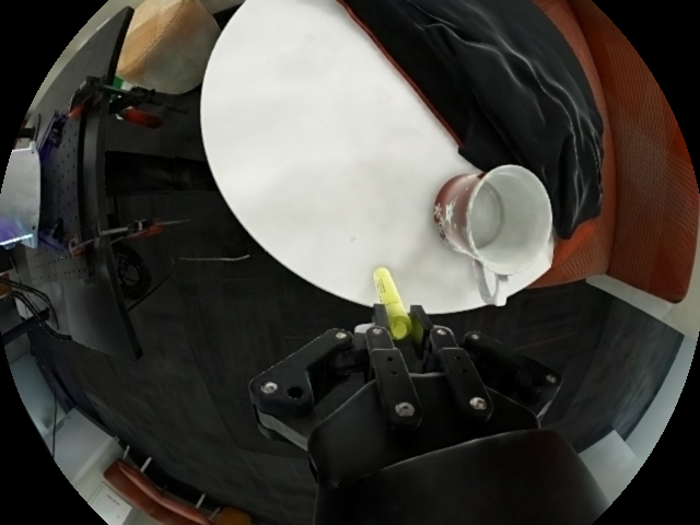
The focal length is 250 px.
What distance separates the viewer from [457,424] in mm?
63

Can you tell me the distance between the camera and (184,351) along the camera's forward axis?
1177mm

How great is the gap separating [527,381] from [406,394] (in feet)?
0.184

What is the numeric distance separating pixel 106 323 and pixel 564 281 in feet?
3.695

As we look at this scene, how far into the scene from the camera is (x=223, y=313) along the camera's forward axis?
42.90 inches

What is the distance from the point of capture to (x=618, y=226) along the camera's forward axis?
46.3 centimetres

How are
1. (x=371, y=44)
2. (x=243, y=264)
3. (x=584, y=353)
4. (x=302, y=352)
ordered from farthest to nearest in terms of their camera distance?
(x=584, y=353)
(x=243, y=264)
(x=371, y=44)
(x=302, y=352)

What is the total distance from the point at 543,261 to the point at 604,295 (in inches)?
63.27

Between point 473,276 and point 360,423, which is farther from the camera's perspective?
point 473,276

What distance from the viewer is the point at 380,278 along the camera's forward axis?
0.756 feet

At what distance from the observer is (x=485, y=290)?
22.5cm

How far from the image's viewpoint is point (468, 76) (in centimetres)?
17.8

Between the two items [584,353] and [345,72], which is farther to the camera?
[584,353]

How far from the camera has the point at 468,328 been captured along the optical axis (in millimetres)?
1058

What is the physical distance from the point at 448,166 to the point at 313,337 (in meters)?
1.004

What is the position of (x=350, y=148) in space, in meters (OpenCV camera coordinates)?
(0.001, -0.123, 0.246)

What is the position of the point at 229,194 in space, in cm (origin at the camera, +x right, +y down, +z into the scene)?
(-14.5, -8.2, 26.2)
